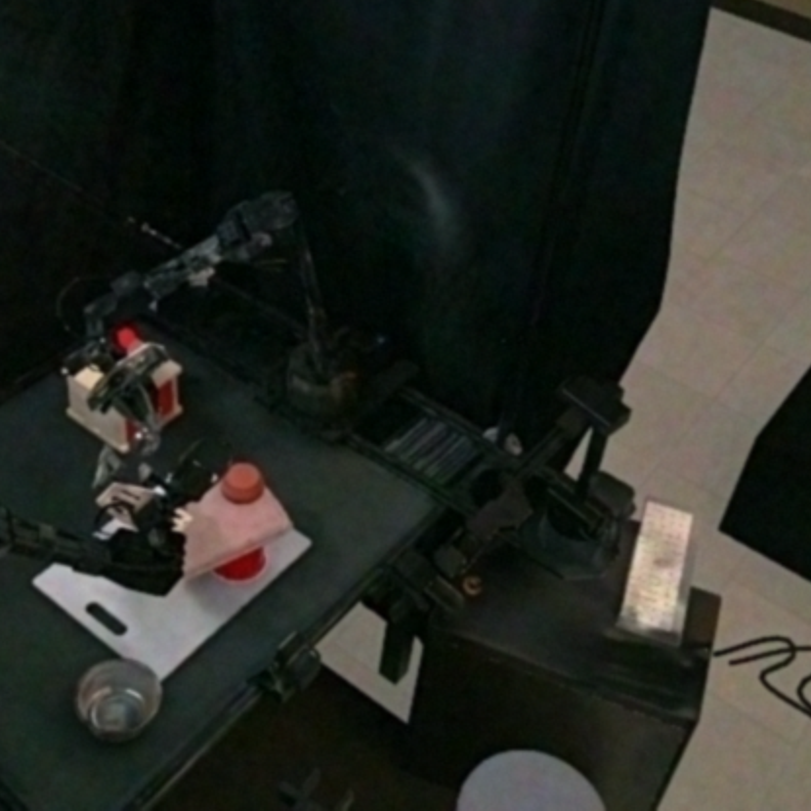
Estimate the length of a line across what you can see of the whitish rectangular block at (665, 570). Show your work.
True span ~ 11.4 cm
Edges: (631, 563), (691, 577)
Span in the image = sqrt((691 - 631)**2 + (577 - 563)**2) = 62 px
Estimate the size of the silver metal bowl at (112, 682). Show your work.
True span ~ 11.9 cm
Edges: (88, 727), (148, 667)
Span in the image = sqrt((148 - 88)**2 + (727 - 667)**2) = 85 px
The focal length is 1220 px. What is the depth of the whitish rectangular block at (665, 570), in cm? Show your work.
Depth = focal length * true span / span in the image = 1220 * 11.4 / 62 = 224.3 cm
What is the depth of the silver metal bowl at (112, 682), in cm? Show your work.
Depth = focal length * true span / span in the image = 1220 * 11.9 / 85 = 170.8 cm
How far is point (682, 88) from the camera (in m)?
1.689
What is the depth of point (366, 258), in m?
2.279
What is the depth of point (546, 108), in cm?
182.3
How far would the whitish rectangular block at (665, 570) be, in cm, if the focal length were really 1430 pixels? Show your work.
Depth = focal length * true span / span in the image = 1430 * 11.4 / 62 = 262.9 cm
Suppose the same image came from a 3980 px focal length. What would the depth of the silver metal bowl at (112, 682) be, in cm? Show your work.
Depth = focal length * true span / span in the image = 3980 * 11.9 / 85 = 557.2 cm
